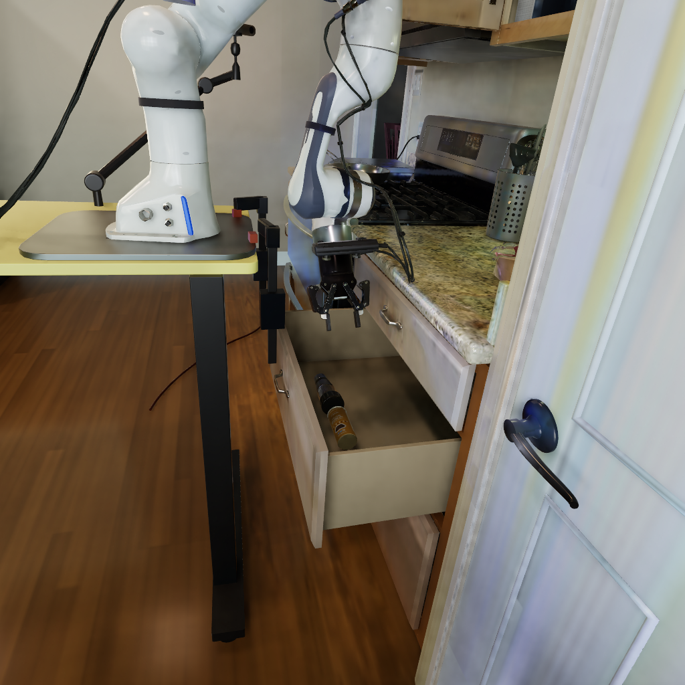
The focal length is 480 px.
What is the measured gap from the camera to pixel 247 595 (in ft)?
4.343

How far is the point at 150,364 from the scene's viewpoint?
2365 millimetres

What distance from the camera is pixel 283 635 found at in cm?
123.1

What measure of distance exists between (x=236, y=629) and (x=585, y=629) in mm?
896

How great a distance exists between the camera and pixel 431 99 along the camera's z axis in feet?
7.529

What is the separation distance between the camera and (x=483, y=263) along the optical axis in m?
1.143

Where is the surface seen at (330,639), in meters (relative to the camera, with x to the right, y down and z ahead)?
(-0.030, 0.758, 1.230)

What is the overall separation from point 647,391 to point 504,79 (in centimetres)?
164.3

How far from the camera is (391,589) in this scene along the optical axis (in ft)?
4.494

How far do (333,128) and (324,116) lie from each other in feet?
0.087

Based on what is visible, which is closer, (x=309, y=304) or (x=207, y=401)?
(x=207, y=401)

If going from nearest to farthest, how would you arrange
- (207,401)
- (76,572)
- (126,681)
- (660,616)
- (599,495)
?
1. (660,616)
2. (599,495)
3. (207,401)
4. (126,681)
5. (76,572)

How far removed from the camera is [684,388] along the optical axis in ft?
1.340

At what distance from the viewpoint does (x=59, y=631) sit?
120.2cm

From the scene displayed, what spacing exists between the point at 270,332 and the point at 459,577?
0.601 m

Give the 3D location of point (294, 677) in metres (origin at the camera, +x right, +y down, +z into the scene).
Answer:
(-0.115, 0.795, 1.144)

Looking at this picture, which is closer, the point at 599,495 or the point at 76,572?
the point at 599,495
